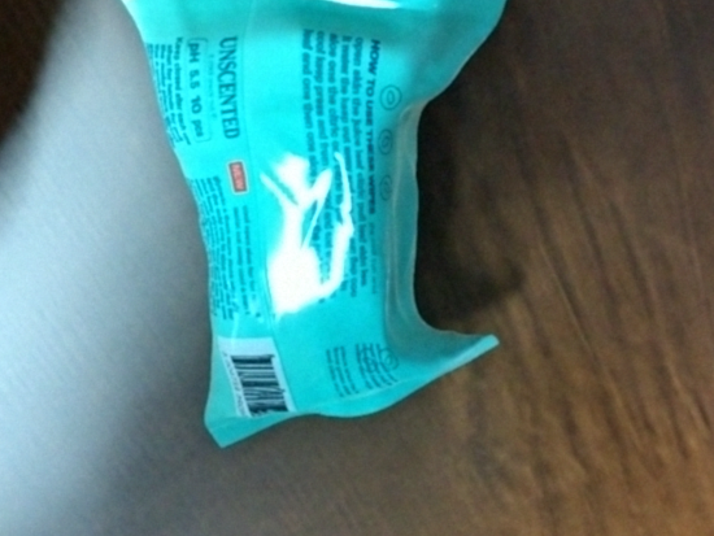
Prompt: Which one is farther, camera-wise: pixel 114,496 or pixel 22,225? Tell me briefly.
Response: Looks like pixel 114,496.

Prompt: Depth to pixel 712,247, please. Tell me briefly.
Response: It's roughly 22.0 centimeters from the lens.

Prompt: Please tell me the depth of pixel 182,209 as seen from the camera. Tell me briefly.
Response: 21.1 centimeters, roughly.

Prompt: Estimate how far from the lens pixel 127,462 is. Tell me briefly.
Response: It's about 24.0 centimeters away.

